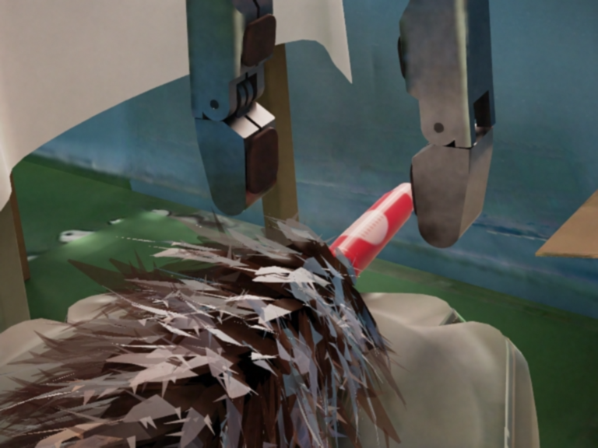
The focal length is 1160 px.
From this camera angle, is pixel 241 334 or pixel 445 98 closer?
pixel 241 334

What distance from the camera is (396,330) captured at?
1.820 feet

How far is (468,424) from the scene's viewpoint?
0.48 metres

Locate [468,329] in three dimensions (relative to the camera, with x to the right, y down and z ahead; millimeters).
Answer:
(82, 51, 559)

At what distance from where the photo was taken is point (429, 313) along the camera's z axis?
57.6 cm

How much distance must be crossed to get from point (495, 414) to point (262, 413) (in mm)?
100

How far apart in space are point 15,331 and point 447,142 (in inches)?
9.67

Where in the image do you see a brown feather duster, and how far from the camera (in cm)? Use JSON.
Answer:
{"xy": [280, 354], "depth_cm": 41.4}

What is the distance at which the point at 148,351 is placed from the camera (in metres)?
0.44

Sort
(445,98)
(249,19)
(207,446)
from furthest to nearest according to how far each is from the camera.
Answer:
1. (249,19)
2. (445,98)
3. (207,446)

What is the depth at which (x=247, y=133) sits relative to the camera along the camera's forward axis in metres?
0.58

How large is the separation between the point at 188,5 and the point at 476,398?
0.23m

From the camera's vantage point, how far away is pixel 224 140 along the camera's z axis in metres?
0.58

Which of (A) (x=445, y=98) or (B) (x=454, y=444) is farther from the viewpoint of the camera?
(A) (x=445, y=98)

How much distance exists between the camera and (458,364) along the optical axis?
0.53 m

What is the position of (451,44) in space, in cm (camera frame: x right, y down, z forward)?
(6.6, -7.8, 50.4)

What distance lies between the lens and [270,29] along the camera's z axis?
574mm

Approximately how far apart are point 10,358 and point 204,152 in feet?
0.46
